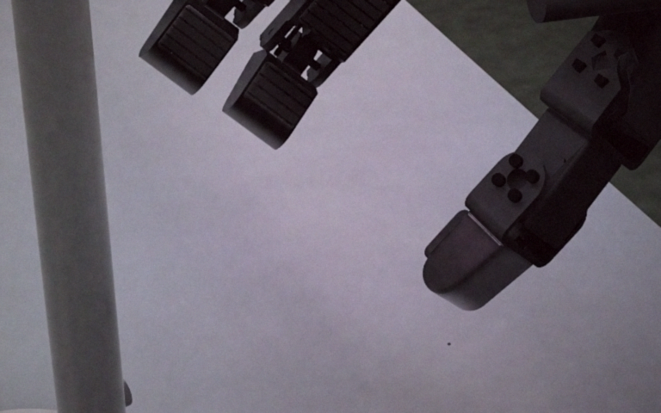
<question>i need the depth for the surface at (76, 145)
Use inches.</question>
<answer>23.4</answer>
<question>how far away is the surface at (619, 40) from the camera in this shot
Use inches.</question>
<answer>23.1</answer>
<question>Let me know the depth of the surface at (645, 134). Use inches.</question>
<answer>23.6</answer>
<question>From where this photo was taken, how far away is the surface at (595, 68) (inches)?</question>
<answer>23.2</answer>
<question>What's nearer the camera in this picture, the surface at (261, 3) or the surface at (629, 7)?</question>
<answer>surface at (629, 7)</answer>
<question>How far apart, point to point, are the surface at (629, 7) and the surface at (595, 68) (inches)?</question>
<answer>8.9</answer>
<question>Estimate the camera's range to the surface at (34, 47). Use inches.</question>
<answer>22.6</answer>
<question>The surface at (261, 3) and the surface at (619, 40): distance (inches)?</question>
<answer>6.8</answer>
